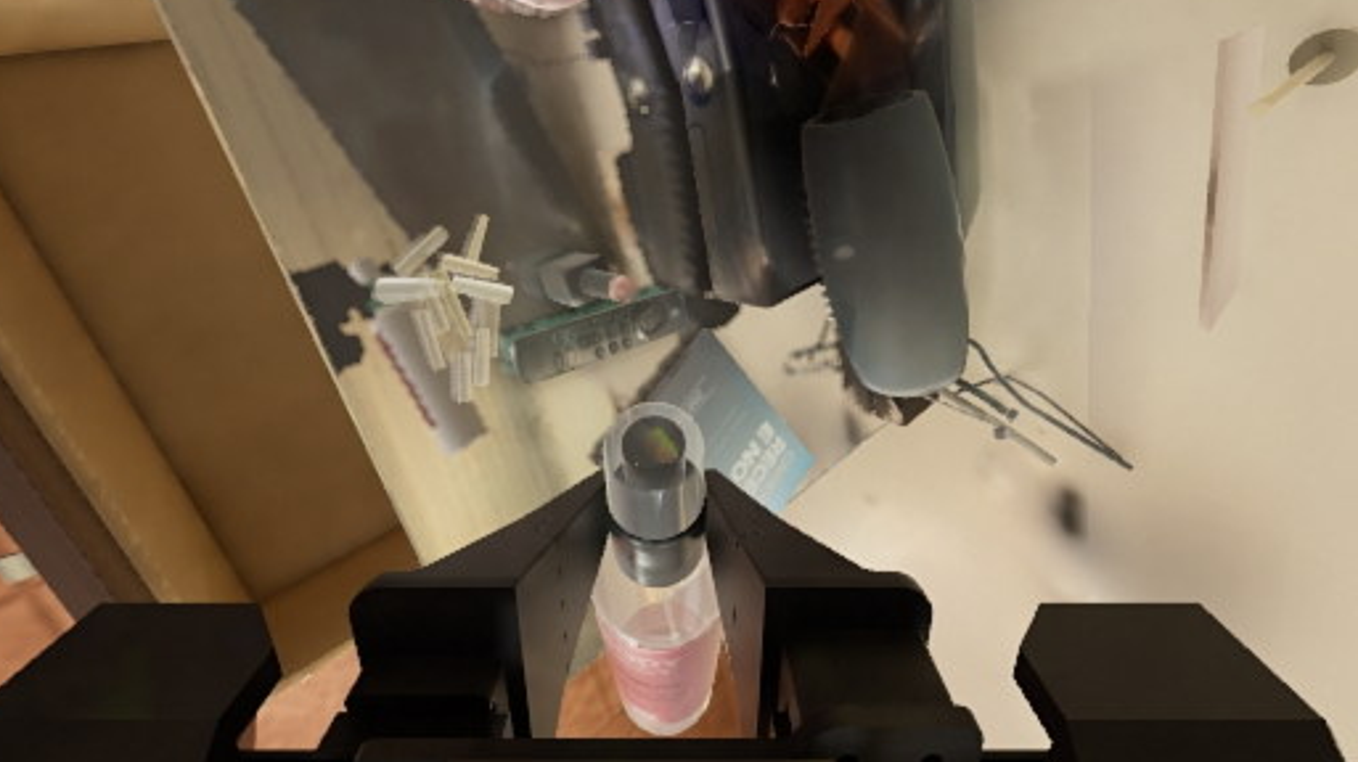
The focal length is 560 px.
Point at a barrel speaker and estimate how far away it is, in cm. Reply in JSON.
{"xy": [872, 234], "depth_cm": 36.3}
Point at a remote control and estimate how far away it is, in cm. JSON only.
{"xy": [623, 334], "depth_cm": 41.9}
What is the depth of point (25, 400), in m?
0.304
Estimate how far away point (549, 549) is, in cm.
10.9
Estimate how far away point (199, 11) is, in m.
0.275
